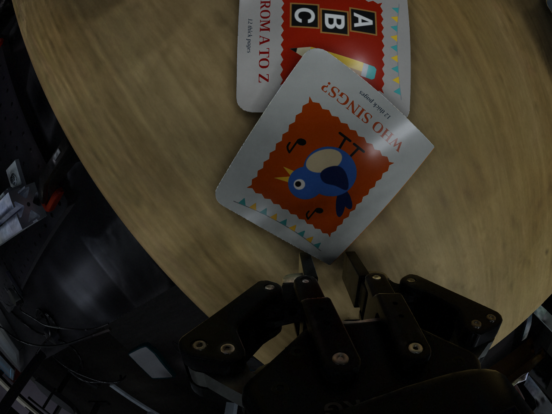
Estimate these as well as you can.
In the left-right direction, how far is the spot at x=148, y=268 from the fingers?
Roughly 17.0 cm to the left.
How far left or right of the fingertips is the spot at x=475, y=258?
14.5 cm to the right, approximately.
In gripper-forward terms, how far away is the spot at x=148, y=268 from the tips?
5.6 cm or so.
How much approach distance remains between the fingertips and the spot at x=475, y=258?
0.8 cm in the pointing direction.
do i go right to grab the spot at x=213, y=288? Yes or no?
no
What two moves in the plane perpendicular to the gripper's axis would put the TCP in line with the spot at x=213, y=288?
The gripper should go 8.4 cm to the left and 2.7 cm down.
